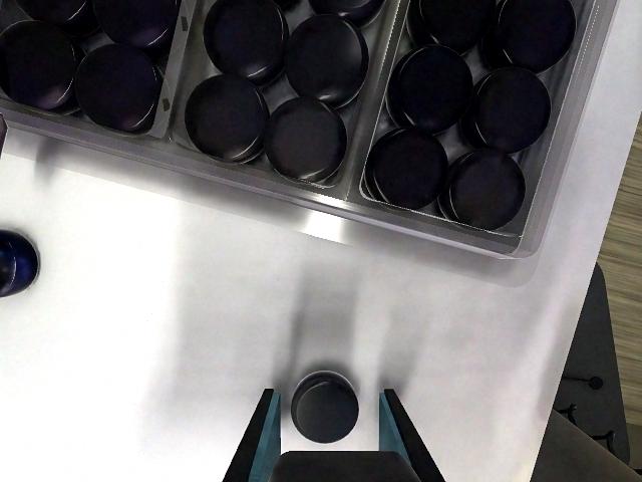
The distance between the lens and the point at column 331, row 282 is 12 cm.
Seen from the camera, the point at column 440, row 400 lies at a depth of 12 cm.
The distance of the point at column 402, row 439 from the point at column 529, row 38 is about 15 cm.
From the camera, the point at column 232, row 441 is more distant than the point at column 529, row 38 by 3 cm.
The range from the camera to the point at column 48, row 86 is 9 cm.
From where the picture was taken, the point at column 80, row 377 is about 12 cm away.
